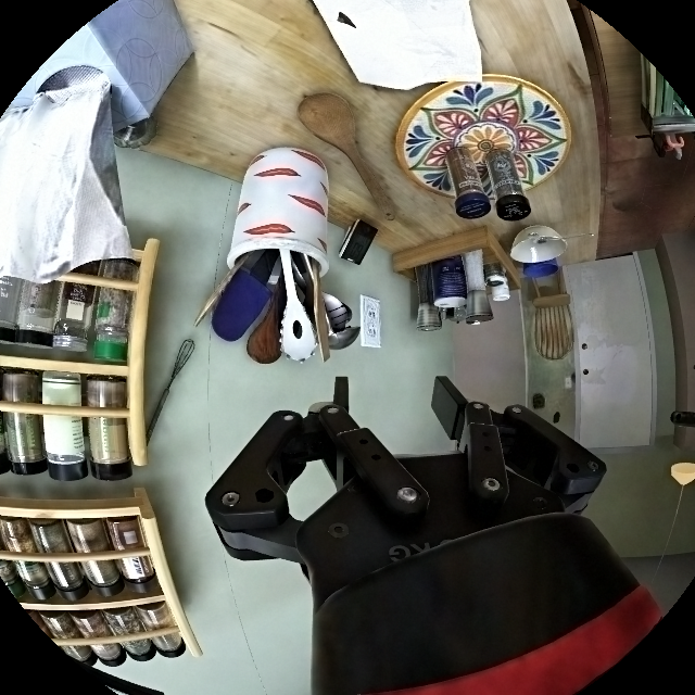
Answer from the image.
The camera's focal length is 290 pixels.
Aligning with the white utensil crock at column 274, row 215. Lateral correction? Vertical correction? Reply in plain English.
110 mm to the left and 133 mm up, then it's aligned.

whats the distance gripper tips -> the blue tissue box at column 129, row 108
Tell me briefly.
294 mm away.

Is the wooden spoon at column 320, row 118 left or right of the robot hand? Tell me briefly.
Left, judging by the image.

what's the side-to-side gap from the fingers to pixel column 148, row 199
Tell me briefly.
For pixel column 148, row 199: 308 mm to the left.

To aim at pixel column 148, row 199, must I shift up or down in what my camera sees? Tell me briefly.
In the picture, up.

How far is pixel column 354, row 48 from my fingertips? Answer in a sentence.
It measures 326 mm.

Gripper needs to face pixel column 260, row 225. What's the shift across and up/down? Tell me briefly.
About 127 mm to the left and 121 mm up.

